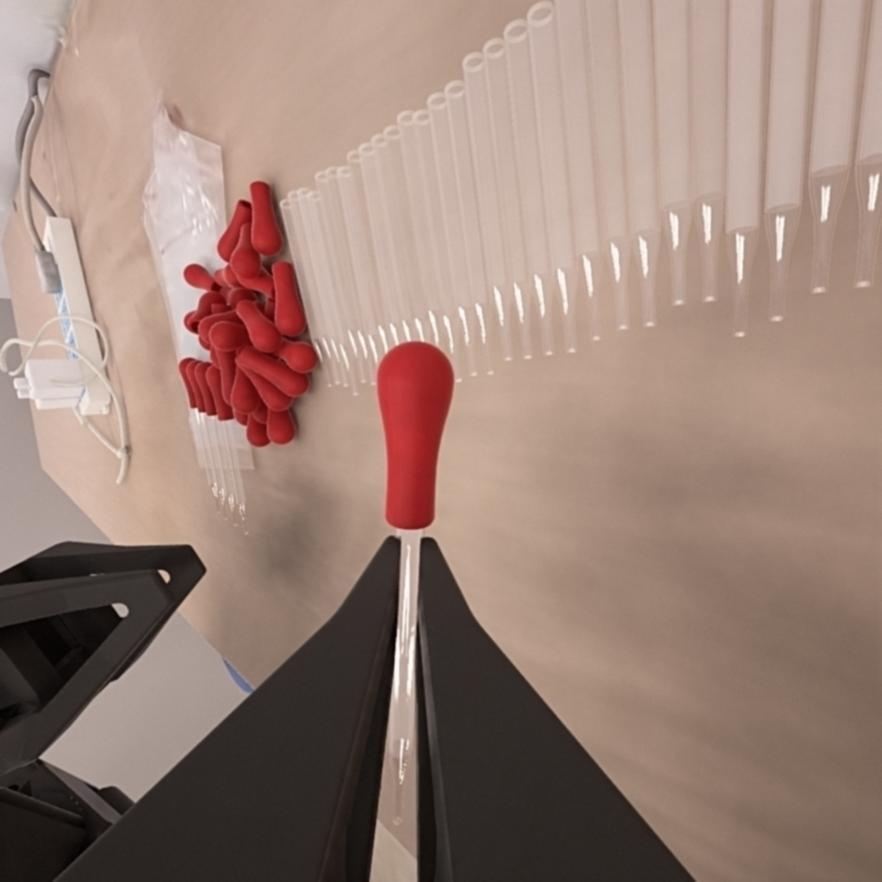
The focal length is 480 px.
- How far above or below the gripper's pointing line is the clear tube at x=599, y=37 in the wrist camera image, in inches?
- It's 4.1 in up.
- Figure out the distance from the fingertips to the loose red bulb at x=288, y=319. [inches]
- Approximately 6.8 in.
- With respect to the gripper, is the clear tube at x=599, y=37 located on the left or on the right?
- Hmm, right.
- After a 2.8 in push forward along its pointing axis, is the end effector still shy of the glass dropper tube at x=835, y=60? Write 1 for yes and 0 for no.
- 0
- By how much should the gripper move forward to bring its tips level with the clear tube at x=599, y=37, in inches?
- Around 3.1 in forward.
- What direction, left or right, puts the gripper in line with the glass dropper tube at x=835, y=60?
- Should be right.
